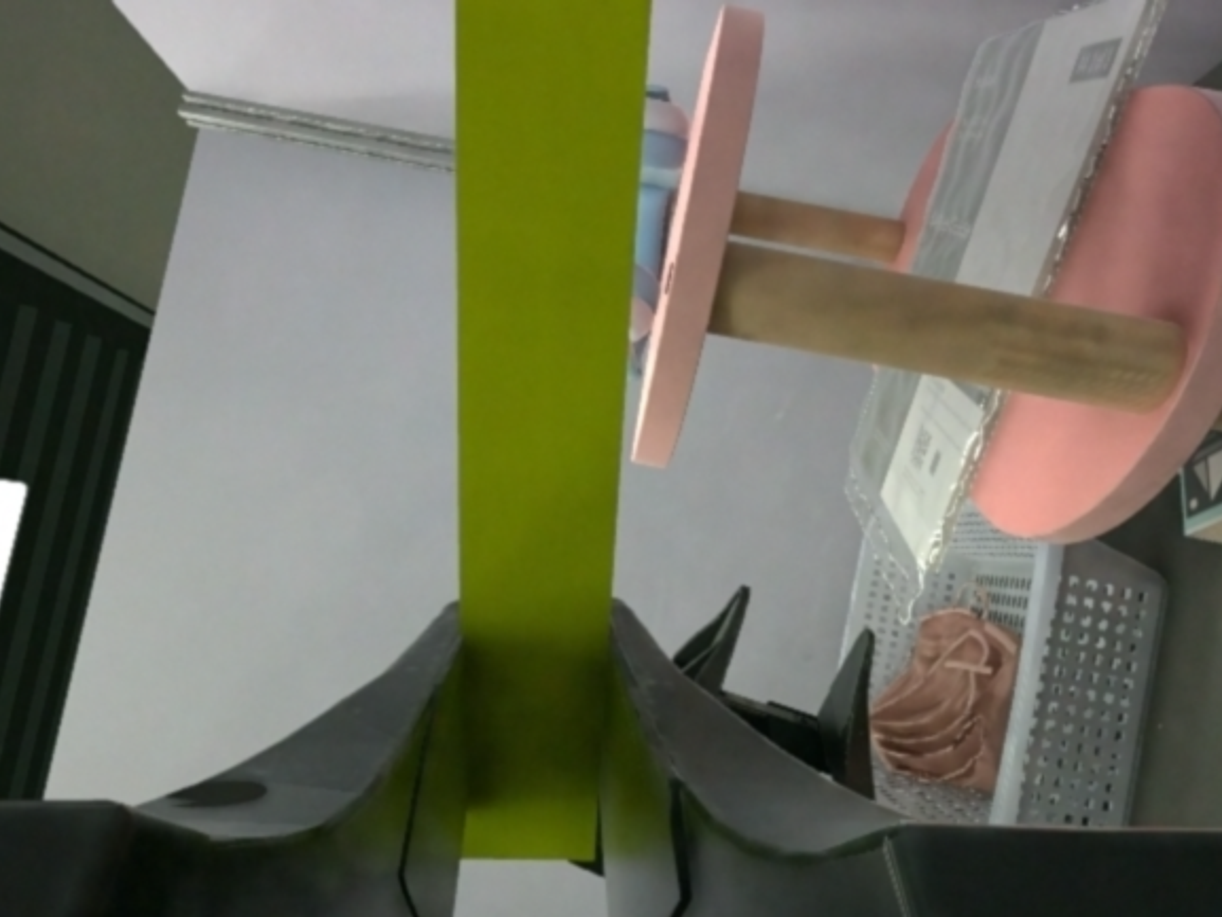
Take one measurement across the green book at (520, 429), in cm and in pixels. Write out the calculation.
Real span ≈ 2.2 cm
Edge pixels: (457, 429), (622, 429)
Span in the image = 622 - 457 = 165 px
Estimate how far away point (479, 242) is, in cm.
9.9
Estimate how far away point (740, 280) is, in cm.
26.3
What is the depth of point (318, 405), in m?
0.93
